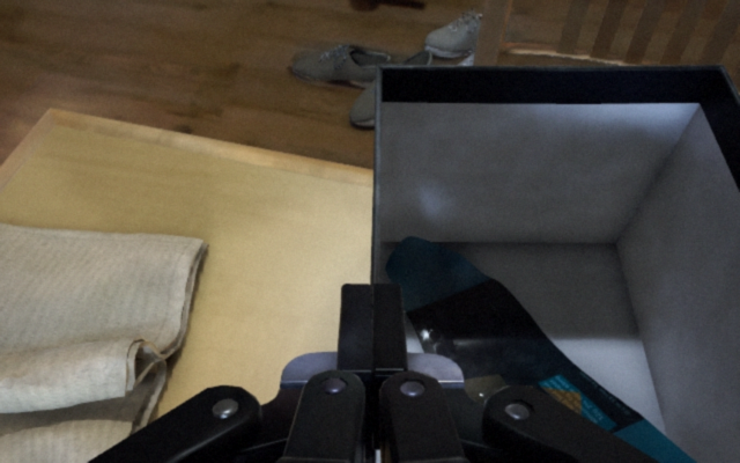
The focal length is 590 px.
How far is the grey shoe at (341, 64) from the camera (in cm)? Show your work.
Actual size ~ 11.0 cm
Edge pixels: (340, 86), (342, 45)
Size in the image = sqrt((342 - 340)**2 + (86 - 45)**2) = 41 px
Distance from the camera = focal length * actual size / size in the image = 590 * 11.0 / 41 = 158.3 cm
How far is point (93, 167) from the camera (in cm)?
43.0
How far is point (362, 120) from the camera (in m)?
1.527
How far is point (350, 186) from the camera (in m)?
0.417
